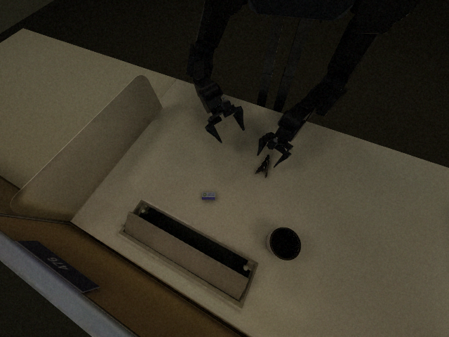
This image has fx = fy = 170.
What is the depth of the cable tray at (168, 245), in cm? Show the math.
Real size ~ 45.9 cm
Opposite edges: (126, 222), (244, 289)
Apparent size = sqrt((244 - 126)**2 + (289 - 222)**2) = 136 px
Distance = focal length * real size / apparent size = 170 * 45.9 / 136 = 57.4 cm
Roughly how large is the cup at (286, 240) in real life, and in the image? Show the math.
Real size ~ 9.4 cm
Opposite edges: (273, 254), (295, 232)
Apparent size = sqrt((295 - 273)**2 + (254 - 232)**2) = 31 px
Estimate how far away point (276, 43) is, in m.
0.655
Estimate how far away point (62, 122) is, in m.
0.869
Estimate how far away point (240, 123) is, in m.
0.656
